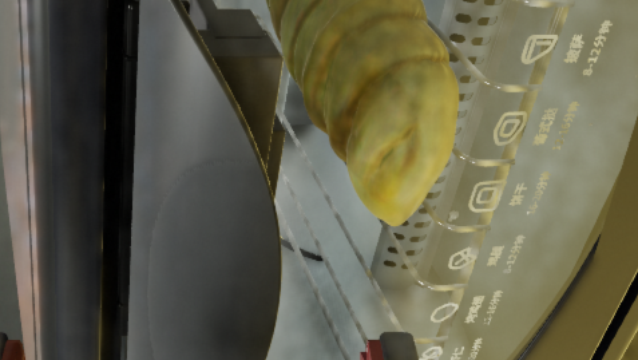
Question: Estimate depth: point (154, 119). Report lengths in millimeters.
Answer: 144mm

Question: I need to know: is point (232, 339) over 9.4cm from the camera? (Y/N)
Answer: Y

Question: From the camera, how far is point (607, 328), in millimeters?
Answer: 269mm

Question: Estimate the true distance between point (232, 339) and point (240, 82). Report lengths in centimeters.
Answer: 4.9cm

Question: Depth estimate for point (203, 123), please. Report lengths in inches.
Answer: 5.3in

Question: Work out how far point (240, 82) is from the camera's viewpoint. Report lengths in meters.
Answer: 0.143m

